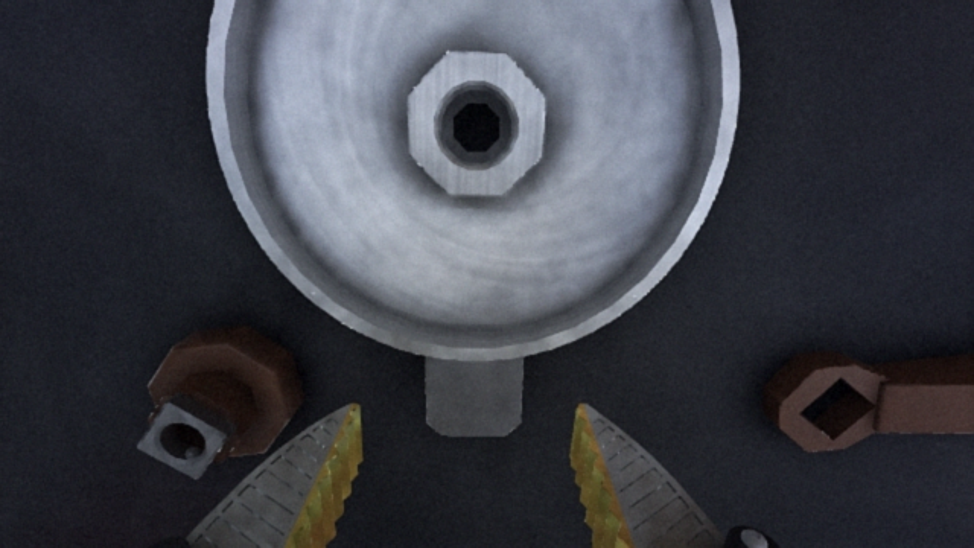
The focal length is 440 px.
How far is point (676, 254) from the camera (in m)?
0.107
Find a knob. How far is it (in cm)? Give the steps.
Location: (242, 399)
Edge pixels: (159, 365), (275, 439)
Size in pixels = √((275 - 159)² + (439 - 365)²) = 138 px
Actual size ≈ 4.0 cm
Depth = focal length · actual size / size in pixels = 440 · 4.0 / 138 = 12.8 cm
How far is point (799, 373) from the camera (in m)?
0.142
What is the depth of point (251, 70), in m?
0.102
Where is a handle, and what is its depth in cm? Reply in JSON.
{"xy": [918, 399], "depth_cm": 13.7}
